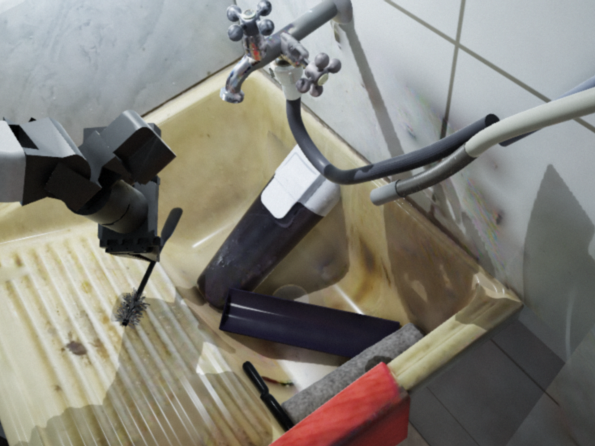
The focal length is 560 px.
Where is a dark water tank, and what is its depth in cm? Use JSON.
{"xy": [254, 246], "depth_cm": 93.9}
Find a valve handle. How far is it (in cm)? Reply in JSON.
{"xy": [315, 79], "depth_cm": 59.0}
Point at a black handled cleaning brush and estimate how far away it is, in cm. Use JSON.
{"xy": [136, 298], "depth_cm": 71.1}
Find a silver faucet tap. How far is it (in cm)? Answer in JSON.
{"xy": [270, 49], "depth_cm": 59.9}
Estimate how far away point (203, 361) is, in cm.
81.0
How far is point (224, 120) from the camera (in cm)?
99.6
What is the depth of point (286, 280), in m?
1.047
